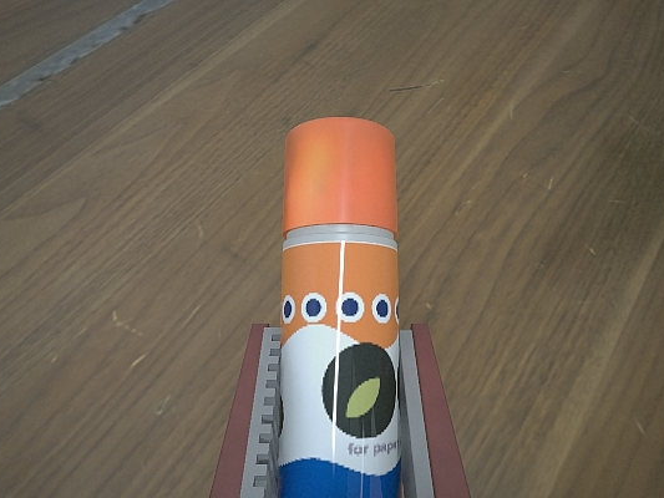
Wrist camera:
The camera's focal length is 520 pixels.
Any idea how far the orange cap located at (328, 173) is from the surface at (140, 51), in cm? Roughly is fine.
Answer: 29 centimetres
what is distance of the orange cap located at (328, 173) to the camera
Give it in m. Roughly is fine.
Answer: 0.11 metres
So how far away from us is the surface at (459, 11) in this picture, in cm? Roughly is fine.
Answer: 38 centimetres
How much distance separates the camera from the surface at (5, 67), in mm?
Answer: 337 millimetres
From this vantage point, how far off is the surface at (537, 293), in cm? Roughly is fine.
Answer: 25 centimetres
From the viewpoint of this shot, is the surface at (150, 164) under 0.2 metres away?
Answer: nope
